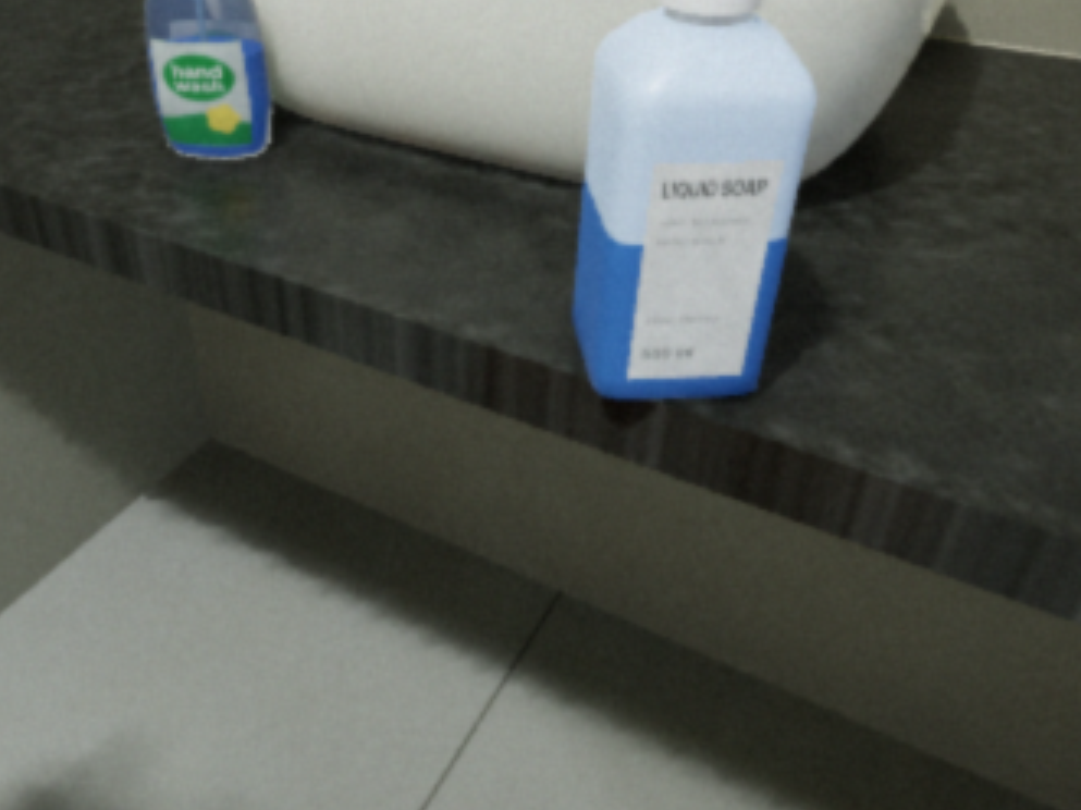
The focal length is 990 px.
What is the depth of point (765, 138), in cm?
32.7
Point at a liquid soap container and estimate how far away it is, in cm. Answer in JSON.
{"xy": [667, 83], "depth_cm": 31.9}
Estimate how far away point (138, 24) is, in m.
0.812
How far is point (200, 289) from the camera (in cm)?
51.3
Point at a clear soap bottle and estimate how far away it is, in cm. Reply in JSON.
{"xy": [217, 80], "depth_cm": 55.6}
